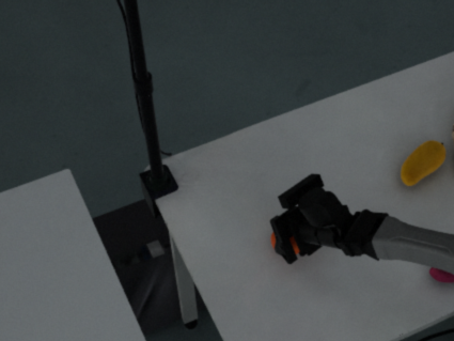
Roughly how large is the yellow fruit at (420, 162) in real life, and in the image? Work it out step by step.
Real span ≈ 11.9 cm
Opposite edges: (400, 178), (443, 146)
Apparent span = √((443 - 400)² + (178 - 146)²) = 54 px
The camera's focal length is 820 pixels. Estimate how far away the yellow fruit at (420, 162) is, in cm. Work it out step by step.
Distance = focal length · real span / apparent span = 820 · 11.9 / 54 = 180.7 cm
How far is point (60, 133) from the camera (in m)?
2.794
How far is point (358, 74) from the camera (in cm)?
296.1
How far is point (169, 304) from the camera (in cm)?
233.7
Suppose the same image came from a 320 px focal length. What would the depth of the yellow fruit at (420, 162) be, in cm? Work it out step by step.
Distance = focal length · real span / apparent span = 320 · 11.9 / 54 = 70.5 cm
